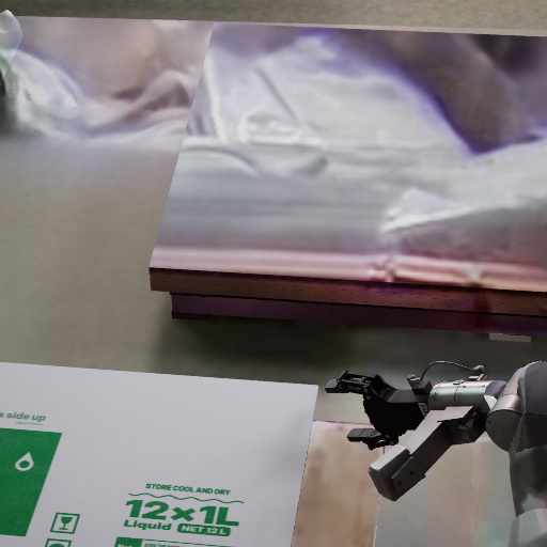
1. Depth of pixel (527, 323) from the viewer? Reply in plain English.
The camera sees pixel (527, 323) at a depth of 339 cm.
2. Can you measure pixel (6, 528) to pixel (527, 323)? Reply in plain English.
The segment joining pixel (6, 528) and pixel (527, 323) has a length of 189 cm.
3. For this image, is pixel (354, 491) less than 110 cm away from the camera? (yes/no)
no
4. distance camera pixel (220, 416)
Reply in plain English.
In camera coordinates, pixel (220, 416) has a depth of 186 cm.
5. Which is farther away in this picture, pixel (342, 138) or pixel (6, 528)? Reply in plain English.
Of pixel (342, 138) and pixel (6, 528), the one sitting further away is pixel (342, 138).
